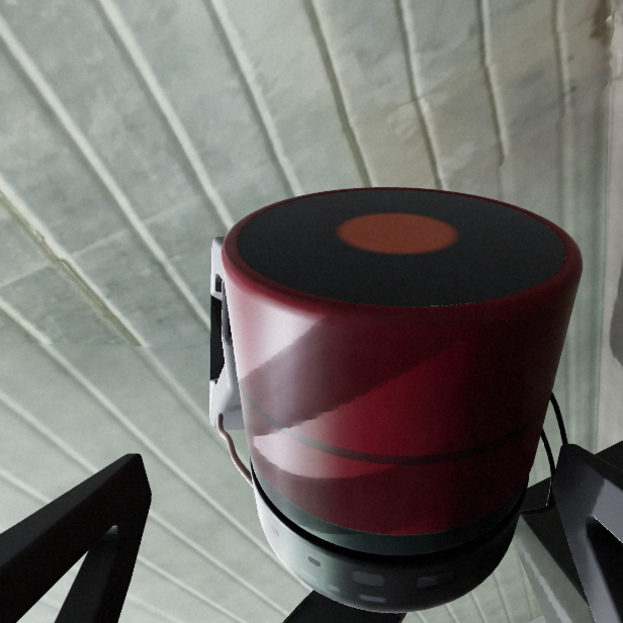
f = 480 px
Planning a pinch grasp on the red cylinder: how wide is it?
approximately 0.054m
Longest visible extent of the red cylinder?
approximately 0.076m
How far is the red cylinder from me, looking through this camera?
approximately 0.069m
